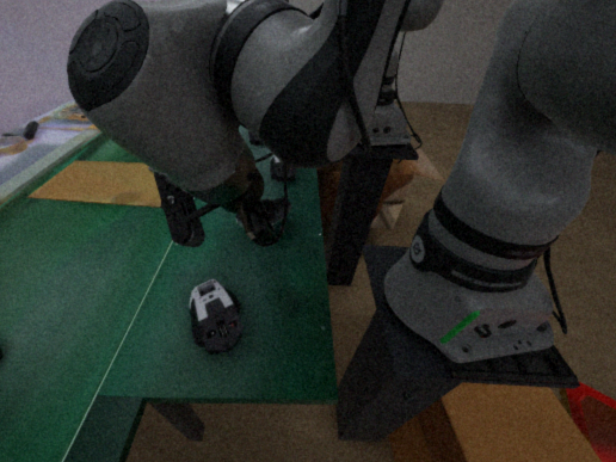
Is the brown cardboard sheet at x=82, y=185 or the point at x=455, y=182 the nearer one? Format: JSON
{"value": "point at x=455, y=182"}
What's the spatial distance between the point at x=524, y=388 and the brown cardboard sheet at x=82, y=185? In inches, please. Format: JSON
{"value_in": 45.8}
What's the camera depth reading for the point at x=109, y=195? In inches, please. Format: JSON
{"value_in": 22.1}
How far is it from the point at x=109, y=195 over to the point at x=86, y=104? In inches, please. Format: JSON
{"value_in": 20.7}
What distance is the point at x=524, y=388 from the camera at? In inches, please. Format: JSON
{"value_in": 27.7}
Is the point at x=469, y=340 more remote from the camera than the point at x=312, y=35? Format: JSON
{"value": true}
